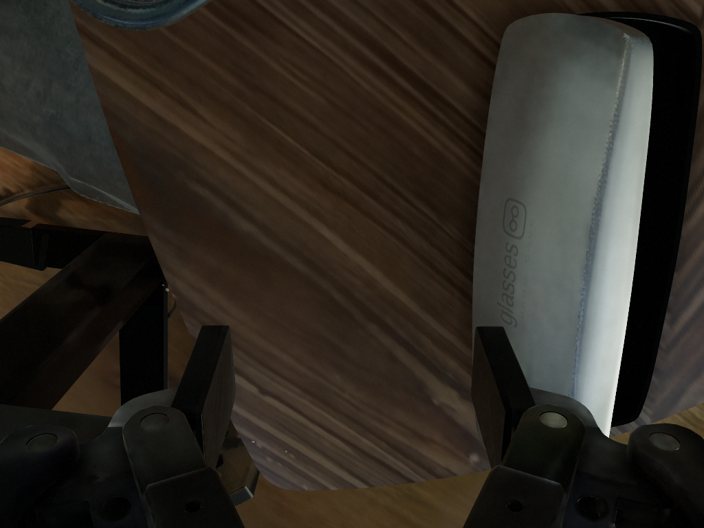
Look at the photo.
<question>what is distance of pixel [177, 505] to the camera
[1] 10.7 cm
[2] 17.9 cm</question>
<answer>1</answer>
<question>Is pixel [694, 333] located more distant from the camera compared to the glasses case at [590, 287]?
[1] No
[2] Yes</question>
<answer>2</answer>
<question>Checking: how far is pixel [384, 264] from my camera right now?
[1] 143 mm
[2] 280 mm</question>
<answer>2</answer>
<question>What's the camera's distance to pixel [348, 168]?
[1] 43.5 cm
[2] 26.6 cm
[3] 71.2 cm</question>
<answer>2</answer>
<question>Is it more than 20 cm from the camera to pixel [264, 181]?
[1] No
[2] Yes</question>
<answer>2</answer>
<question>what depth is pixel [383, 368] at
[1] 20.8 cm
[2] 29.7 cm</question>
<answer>2</answer>
